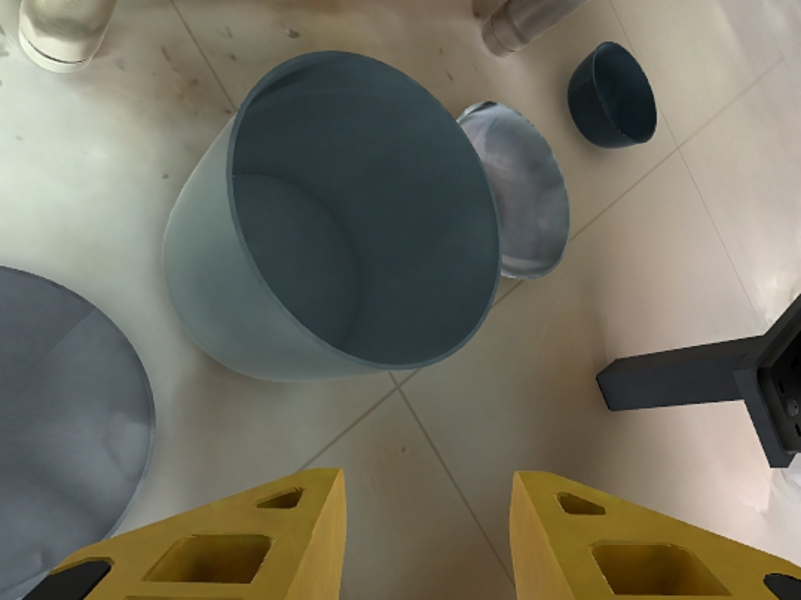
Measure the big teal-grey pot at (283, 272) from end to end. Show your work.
Actual size ≈ 20.3 cm
Edges: (251, 376), (436, 99)
Apparent size = √((436 − 251)² + (376 − 99)²) = 333 px
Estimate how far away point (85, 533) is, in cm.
34.4
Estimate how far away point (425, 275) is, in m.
0.445
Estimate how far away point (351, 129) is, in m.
0.422
